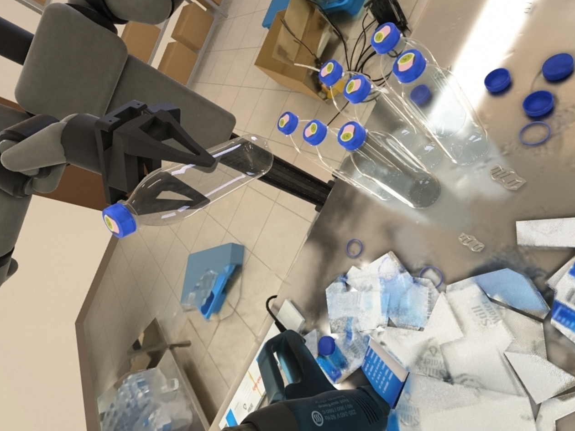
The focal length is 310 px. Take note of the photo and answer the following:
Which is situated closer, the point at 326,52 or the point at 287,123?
the point at 287,123

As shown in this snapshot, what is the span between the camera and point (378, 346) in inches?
17.29

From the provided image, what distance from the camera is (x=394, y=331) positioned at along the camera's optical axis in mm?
422

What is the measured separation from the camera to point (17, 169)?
318 millimetres

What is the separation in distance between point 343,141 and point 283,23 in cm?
195.3

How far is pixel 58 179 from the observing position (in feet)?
1.223

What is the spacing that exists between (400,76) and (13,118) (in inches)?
25.27

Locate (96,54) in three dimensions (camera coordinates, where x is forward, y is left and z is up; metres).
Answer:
(0.557, 0.345, 0.293)

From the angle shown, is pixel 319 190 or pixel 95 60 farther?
pixel 319 190

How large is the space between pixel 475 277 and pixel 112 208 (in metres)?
0.402

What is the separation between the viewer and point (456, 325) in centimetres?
37.4

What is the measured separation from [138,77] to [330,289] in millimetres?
570

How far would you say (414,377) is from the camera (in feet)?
1.286

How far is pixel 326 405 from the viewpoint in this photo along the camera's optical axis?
35.1 centimetres

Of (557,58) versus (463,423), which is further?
(557,58)

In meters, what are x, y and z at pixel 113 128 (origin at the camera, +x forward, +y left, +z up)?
(0.282, 0.159, 0.080)

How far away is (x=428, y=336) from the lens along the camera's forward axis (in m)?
0.391
